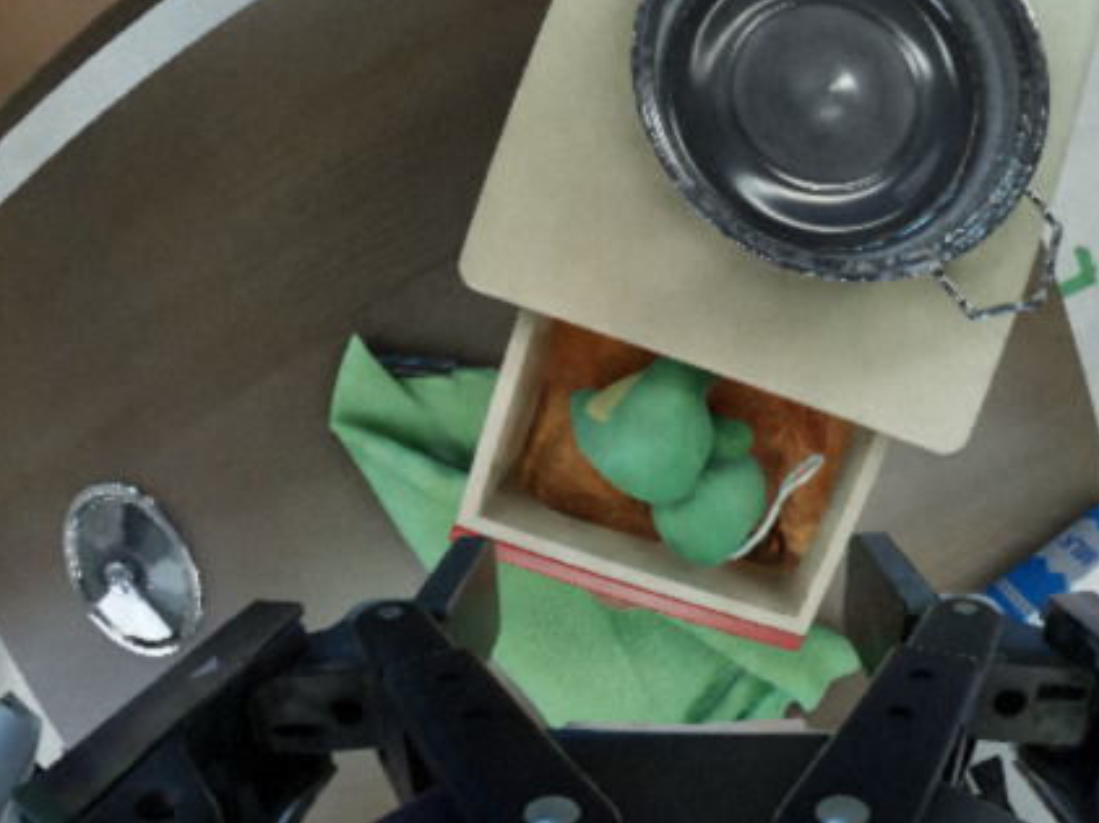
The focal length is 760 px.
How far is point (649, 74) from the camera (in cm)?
15.9
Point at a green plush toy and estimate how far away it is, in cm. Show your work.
Position in the image: (720, 509)
Opposite edges: (605, 388), (771, 523)
Span in pixels = √((771 - 605)² + (523 - 388)²) = 214 px
Actual span ≈ 6.2 cm
Distance from the camera = focal length · actual span / span in pixels = 760 · 6.2 / 214 = 22.0 cm
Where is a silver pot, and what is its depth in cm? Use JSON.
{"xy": [873, 32], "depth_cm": 17.9}
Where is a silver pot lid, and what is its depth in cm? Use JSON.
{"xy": [131, 556], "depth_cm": 32.2}
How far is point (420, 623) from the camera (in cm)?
10.3
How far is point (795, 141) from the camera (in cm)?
18.5
